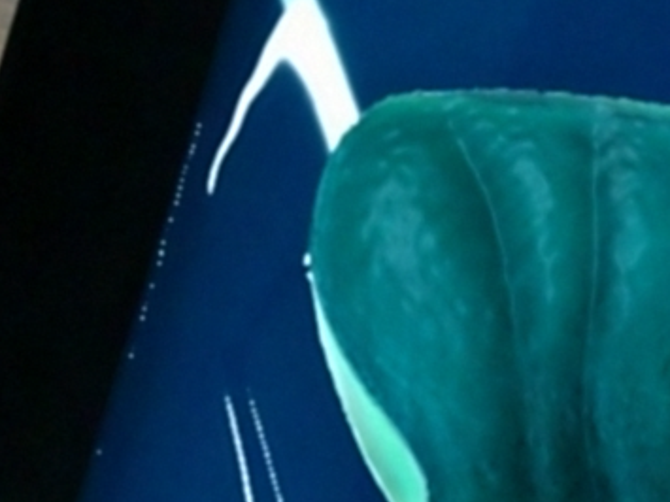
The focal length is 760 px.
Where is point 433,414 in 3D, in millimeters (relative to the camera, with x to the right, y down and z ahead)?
(14, 23, 104)

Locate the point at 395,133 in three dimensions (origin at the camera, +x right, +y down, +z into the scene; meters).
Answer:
(0.010, -0.017, 0.114)

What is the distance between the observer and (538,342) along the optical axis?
0.326 feet

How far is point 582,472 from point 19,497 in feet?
0.300

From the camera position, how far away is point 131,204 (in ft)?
0.463

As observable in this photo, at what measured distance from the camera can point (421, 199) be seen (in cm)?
10.9

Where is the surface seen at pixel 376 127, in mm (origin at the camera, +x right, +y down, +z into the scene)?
(8, -18, 116)

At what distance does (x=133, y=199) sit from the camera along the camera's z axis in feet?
0.463

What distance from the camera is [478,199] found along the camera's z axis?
107mm

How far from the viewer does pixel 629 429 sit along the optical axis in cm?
9.4

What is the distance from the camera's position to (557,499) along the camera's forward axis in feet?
0.319

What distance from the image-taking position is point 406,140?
0.113 m

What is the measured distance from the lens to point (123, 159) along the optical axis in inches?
5.42
